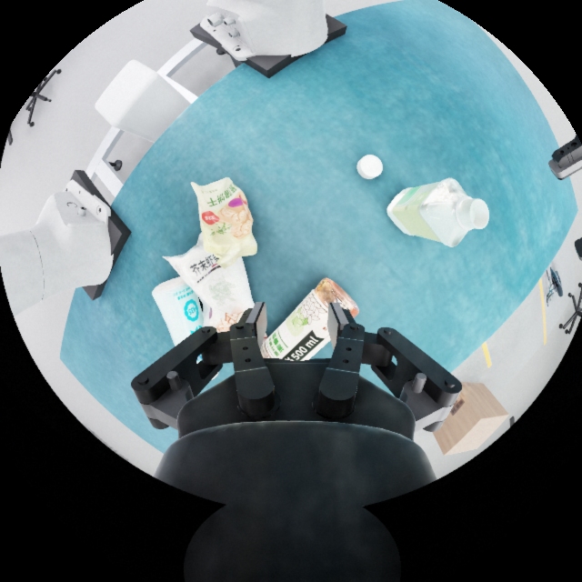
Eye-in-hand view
How should I move, left or right, to get my gripper in line with the clear bottle @ (424, 208)? Answer: Right
What is the two-direction offset between the gripper axis and the yellow snack bag @ (217, 232)? Answer: Left by 8.9 centimetres and up by 5.6 centimetres
Give me the side offset to point (372, 326), measured from the fingertips. Answer: Right by 12.4 centimetres
Lateral offset direction of point (175, 177) relative to the TCP: left or right? Answer: Left
Please say whether point (118, 265) lies to the right of the robot's hand. Yes or no? Answer: No
As viewed from the wrist camera, by how much is the clear bottle @ (424, 208) above or below the gripper's line? Answer: Up by 8.7 centimetres
Along the approach vector, what's the offset from the TCP to the yellow snack bag @ (217, 232)? Answer: 9.6 centimetres
